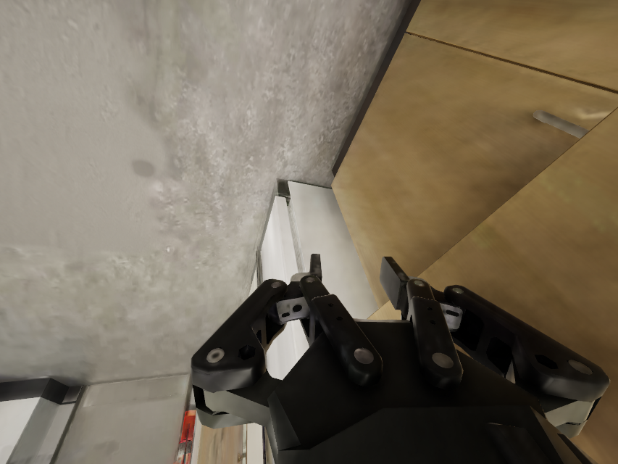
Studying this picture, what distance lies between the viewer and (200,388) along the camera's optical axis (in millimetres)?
80

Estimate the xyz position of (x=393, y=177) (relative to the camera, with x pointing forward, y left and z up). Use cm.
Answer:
(50.9, -19.7, 12.8)

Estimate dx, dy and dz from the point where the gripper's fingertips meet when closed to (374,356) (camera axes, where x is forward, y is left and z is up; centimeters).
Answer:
(-10.1, 1.1, -1.4)

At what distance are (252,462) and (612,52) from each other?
1217 mm

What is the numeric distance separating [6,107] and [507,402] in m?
1.08

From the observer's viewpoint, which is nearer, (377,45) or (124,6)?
(124,6)

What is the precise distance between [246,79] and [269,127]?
14.7cm

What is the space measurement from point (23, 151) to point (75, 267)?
61.4 centimetres

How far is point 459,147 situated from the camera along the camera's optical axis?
1.193ft

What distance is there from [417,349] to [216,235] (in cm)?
110.3

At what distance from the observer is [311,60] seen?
2.059ft

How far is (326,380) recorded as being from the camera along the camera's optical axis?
0.228 ft

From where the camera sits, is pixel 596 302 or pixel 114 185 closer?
pixel 596 302

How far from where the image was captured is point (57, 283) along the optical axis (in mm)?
1144

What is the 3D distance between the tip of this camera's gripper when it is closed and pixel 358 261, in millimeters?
550

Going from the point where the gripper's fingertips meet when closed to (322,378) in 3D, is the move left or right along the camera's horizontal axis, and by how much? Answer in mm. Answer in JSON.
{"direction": "left", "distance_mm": 27}

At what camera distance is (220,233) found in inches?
41.91

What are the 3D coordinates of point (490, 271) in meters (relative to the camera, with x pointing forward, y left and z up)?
(0.143, -0.120, -0.026)

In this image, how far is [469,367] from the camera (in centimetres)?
7.6

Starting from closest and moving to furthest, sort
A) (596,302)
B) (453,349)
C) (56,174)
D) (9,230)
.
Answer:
(453,349), (596,302), (56,174), (9,230)

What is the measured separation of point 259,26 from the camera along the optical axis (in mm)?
561

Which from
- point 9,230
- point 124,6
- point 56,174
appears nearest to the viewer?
point 124,6

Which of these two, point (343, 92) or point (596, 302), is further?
point (343, 92)

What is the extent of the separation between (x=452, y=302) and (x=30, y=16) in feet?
3.06

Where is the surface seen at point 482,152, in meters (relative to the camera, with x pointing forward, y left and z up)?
(0.328, -0.263, 0.120)

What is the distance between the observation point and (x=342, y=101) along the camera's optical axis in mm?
718

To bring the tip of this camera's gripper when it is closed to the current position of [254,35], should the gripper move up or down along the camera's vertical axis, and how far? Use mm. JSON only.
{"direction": "up", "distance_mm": 529}
